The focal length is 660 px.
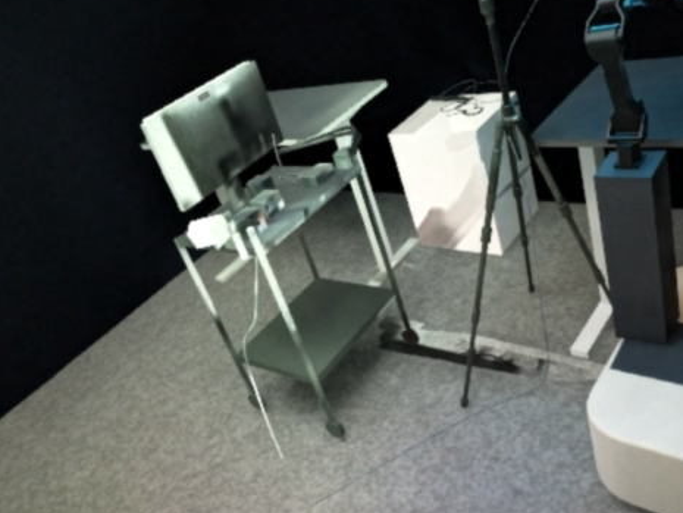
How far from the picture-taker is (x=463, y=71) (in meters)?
3.188

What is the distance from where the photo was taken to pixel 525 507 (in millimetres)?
1949

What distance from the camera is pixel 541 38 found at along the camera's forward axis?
2851mm

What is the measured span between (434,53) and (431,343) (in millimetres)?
1436

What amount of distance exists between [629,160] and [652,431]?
2.244ft

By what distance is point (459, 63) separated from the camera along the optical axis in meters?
3.175

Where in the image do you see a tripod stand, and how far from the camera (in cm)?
(483,2), 180.4 cm

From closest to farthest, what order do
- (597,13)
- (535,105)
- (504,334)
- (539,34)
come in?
(597,13) < (504,334) < (539,34) < (535,105)

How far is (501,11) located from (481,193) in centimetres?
78.5

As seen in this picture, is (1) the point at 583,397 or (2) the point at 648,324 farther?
(1) the point at 583,397

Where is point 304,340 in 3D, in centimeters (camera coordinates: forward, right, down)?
(249.5, -13.9, 31.6)

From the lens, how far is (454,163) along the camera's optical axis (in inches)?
115.50

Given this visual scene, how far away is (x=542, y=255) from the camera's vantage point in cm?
298.1

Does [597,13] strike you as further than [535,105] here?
No

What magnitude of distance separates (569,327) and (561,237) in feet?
2.107

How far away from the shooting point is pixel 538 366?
7.910ft

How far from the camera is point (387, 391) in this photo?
100.21 inches

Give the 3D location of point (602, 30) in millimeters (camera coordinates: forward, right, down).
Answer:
(1488, 584, -505)
